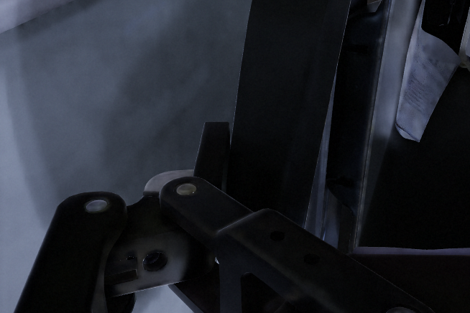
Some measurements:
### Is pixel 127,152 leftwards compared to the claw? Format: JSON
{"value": true}

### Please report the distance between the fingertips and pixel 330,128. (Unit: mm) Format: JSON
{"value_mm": 254}

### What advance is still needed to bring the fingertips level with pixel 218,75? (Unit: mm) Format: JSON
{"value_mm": 389}

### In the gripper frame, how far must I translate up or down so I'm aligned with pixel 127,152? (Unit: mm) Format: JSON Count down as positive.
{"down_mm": 112}

